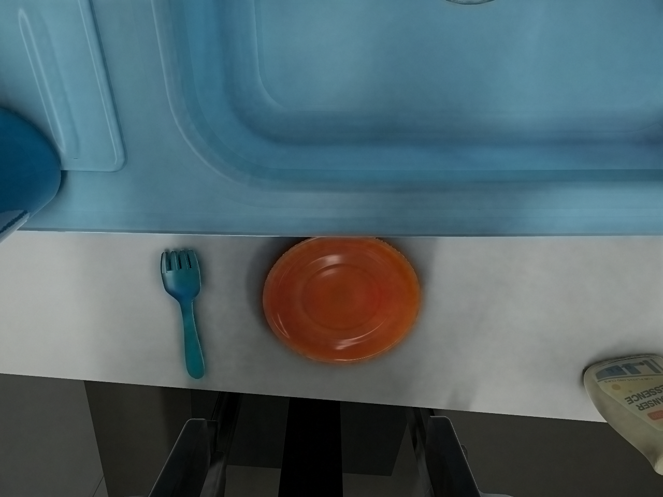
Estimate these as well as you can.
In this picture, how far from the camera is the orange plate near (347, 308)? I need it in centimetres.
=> Roughly 26.3 cm.
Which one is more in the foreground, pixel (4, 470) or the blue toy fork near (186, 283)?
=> The blue toy fork near (186, 283).
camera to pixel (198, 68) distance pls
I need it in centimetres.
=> Roughly 12.8 cm.
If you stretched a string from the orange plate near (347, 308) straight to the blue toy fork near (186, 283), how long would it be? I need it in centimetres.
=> Roughly 10.4 cm.
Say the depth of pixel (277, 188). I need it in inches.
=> Roughly 4.9 in.
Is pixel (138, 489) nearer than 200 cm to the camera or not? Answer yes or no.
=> Yes.
